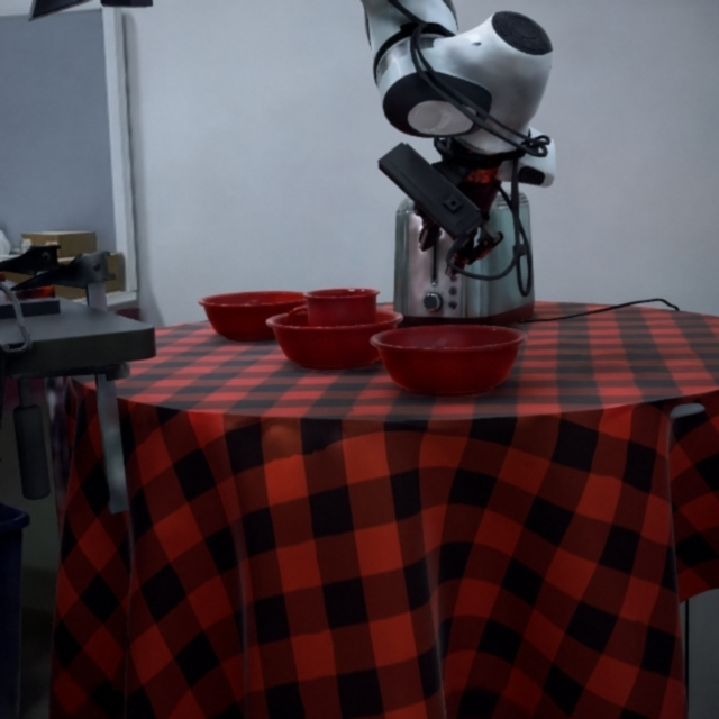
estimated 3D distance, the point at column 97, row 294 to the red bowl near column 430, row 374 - 0.34 meters
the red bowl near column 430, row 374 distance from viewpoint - 1.15 meters
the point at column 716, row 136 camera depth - 1.81 meters
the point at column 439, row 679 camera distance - 1.09 meters
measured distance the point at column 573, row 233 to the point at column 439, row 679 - 1.04 meters
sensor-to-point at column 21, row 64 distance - 2.37 meters
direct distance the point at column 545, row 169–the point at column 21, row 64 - 1.46 meters
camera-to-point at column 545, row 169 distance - 1.29 meters
